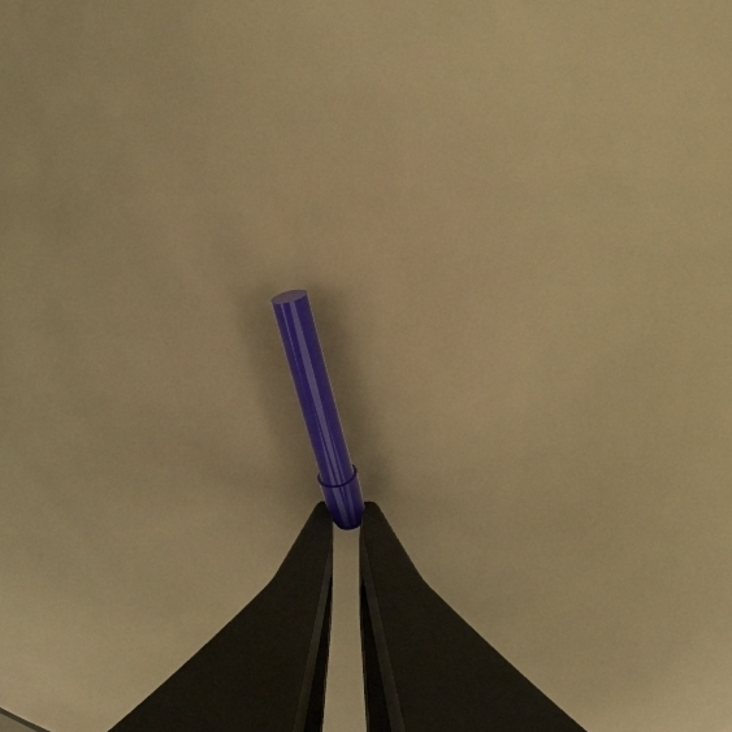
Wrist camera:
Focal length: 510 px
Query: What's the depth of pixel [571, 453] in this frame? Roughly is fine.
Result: 0.11 meters.
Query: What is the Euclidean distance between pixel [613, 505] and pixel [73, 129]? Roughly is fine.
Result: 0.15 meters.
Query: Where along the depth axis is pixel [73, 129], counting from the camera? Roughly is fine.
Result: 0.07 meters.
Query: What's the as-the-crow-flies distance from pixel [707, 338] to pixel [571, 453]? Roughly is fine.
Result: 0.04 meters.
